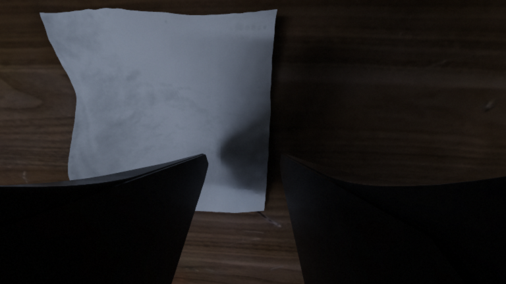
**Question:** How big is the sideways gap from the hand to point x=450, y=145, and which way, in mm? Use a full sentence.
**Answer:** Taken left-right from the claw, point x=450, y=145 is located 156 mm right.

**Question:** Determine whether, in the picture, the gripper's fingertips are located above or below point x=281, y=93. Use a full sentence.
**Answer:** The gripper's fingertips appear below point x=281, y=93 in the picture.

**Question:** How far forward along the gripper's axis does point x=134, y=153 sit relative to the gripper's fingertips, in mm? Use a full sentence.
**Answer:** The gripper's remaining advance to be level with point x=134, y=153 is 11 mm.

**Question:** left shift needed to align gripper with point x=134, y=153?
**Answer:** Yes.

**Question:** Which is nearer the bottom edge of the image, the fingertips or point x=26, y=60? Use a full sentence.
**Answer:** The fingertips are closer to the bottom edge than point x=26, y=60.

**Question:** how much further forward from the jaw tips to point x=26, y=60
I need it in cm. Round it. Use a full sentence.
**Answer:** Along the gripper's pointing direction, point x=26, y=60 lies ahead of the fingertips by 6 cm.

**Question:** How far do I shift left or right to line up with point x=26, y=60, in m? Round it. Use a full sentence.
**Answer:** The arm's lateral step to align the jaws with point x=26, y=60 is 0.17 m left.

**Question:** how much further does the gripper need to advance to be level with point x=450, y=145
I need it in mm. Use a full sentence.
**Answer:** The forward distance from the fingertips along the gripper's axis to point x=450, y=145 is 12 mm.

